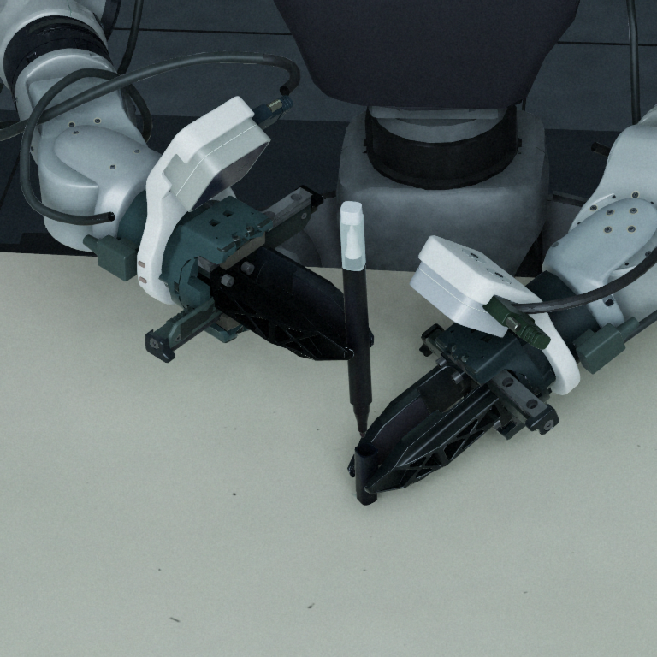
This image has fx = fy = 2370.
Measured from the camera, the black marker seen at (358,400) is 1.2 metres away.
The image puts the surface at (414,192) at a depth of 1.5 metres.
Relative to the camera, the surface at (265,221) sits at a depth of 1.2 metres.
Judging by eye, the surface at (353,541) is 1.2 metres from the camera.
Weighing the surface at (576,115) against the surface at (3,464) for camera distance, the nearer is the surface at (3,464).
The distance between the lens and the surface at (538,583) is 1.2 metres.
